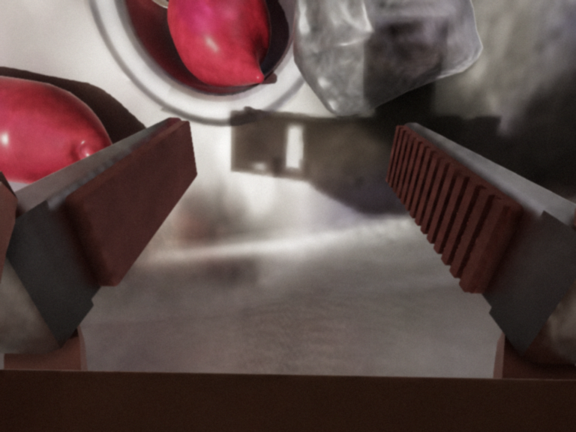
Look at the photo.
1. How far does the TCP still need to travel forward to reach the level of the spot at x=328, y=127?
approx. 4.9 centimetres
2. Report the distance the spot at x=15, y=14 lies ahead of the fingertips along the gripper's heading.
approx. 5.4 centimetres
3. how far to strafe and how far to raise or lower to aim at the spot at x=279, y=215
0.7 centimetres left and 5.5 centimetres down
4. How far must the end effector travel sideways and vertically to aim directly at the spot at x=15, y=14?
12.6 centimetres left and 4.3 centimetres up
5. Is the spot at x=328, y=127 to the gripper's left or to its right?
right
